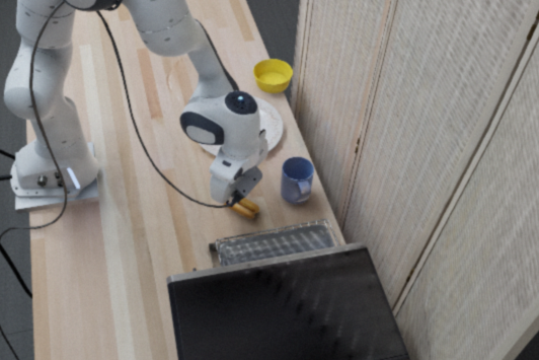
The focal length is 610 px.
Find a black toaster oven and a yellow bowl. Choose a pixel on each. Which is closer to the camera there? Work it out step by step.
Black toaster oven: pixel (252, 355), depth ~ 109.9 cm
Yellow bowl: pixel (265, 73), depth ~ 191.1 cm
Comparison: 109.9 < 191.1
Closer: black toaster oven
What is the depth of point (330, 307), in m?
1.16
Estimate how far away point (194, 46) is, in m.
1.23
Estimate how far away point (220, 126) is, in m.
1.32
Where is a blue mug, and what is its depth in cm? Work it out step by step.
Pixel: (294, 192)
Edge pixels: (294, 203), (299, 157)
Size in pixels = sqrt((299 - 294)**2 + (203 - 157)**2) = 46 px
True size ~ 12.1 cm
Depth = focal length * true size / size in pixels = 610 * 12.1 / 46 = 160.5 cm
